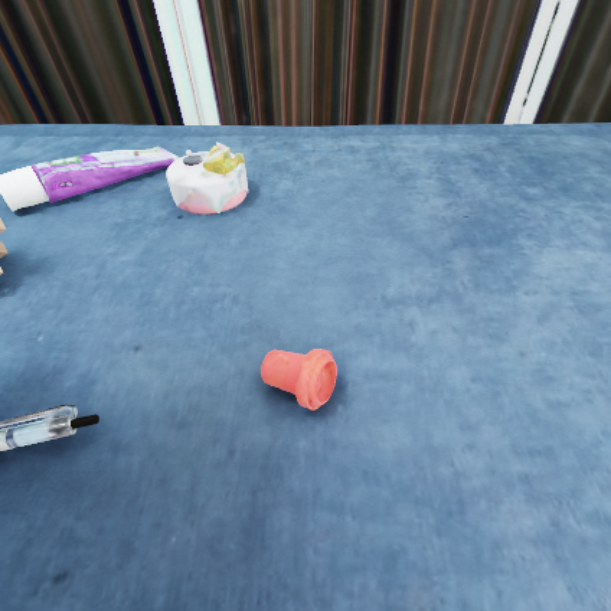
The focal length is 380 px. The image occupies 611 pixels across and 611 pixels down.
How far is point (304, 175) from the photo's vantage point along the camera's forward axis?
0.399 meters

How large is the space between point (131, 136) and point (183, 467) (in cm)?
45.3

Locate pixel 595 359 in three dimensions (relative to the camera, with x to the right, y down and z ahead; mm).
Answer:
(167, 31, 220)

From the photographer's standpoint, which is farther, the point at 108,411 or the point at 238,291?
the point at 238,291

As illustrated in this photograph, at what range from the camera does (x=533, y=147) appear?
43.2 cm

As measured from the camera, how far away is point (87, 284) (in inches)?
11.08

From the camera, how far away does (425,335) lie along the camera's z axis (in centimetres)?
23.7

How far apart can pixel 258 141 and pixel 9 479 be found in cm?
40.7

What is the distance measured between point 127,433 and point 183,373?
0.042 metres

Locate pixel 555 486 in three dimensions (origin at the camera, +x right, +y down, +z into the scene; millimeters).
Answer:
(112, 81, 170)

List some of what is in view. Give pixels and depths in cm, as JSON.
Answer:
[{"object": "small stopper shaped toy", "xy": [309, 372], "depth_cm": 18.3}, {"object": "tube", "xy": [71, 179], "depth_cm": 36.3}]

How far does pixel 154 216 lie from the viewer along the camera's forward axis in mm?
347

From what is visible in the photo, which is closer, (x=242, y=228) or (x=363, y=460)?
(x=363, y=460)

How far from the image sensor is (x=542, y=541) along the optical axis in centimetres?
15.5

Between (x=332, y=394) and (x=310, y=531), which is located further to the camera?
(x=332, y=394)

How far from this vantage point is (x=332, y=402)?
20.5 centimetres

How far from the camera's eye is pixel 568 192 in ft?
1.177

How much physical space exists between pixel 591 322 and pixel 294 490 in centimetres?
21.1
